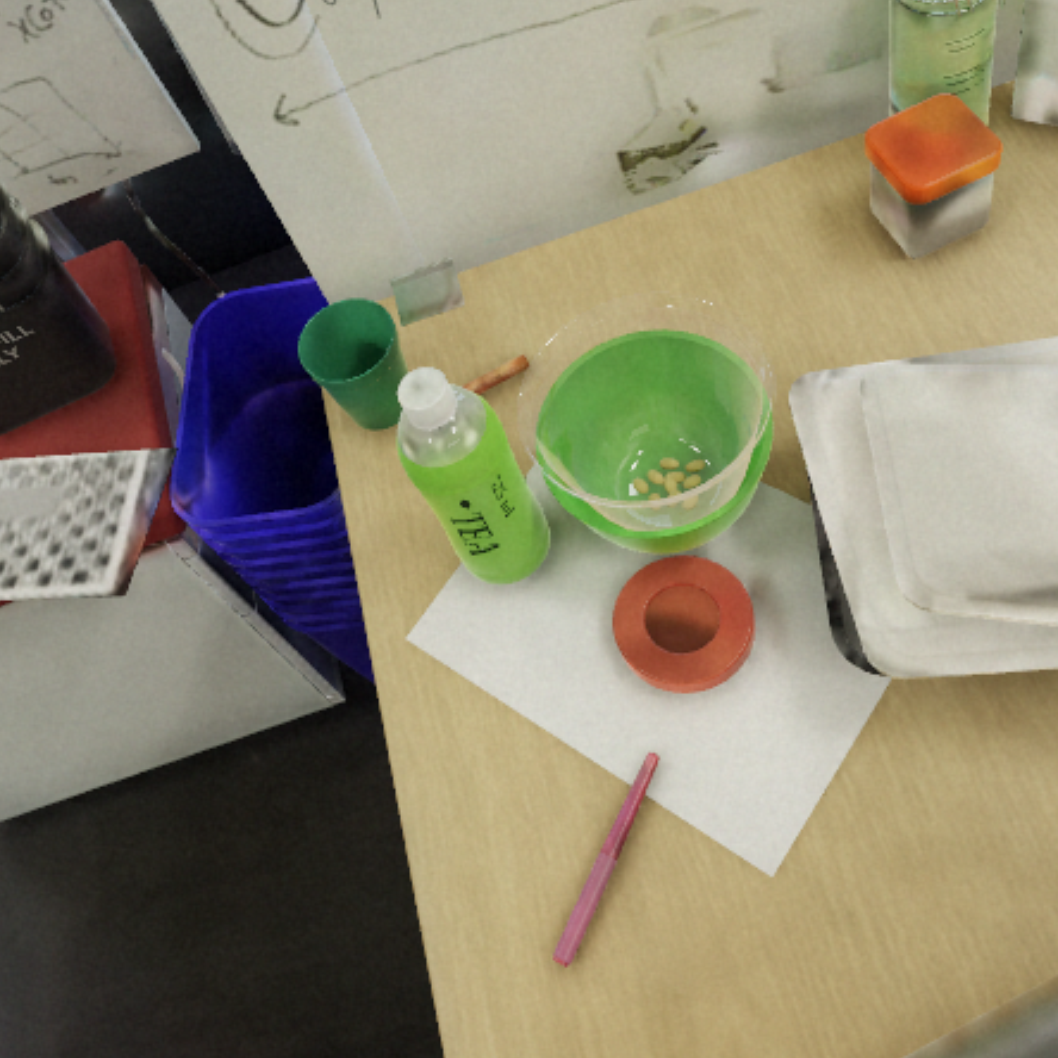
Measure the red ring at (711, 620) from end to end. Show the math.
Physical span ≈ 9.0 cm
Edges: (612, 624), (755, 624)
Span in pixels = 755 - 612 = 143 px
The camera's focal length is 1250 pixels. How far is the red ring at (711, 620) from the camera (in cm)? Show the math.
Depth = focal length * physical span / span in pixels = 1250 * 9.0 / 143 = 78.7 cm
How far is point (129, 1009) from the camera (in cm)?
157.0
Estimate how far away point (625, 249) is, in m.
1.005
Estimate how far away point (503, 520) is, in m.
0.810
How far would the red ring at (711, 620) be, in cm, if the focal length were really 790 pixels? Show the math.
Depth = focal length * physical span / span in pixels = 790 * 9.0 / 143 = 49.7 cm
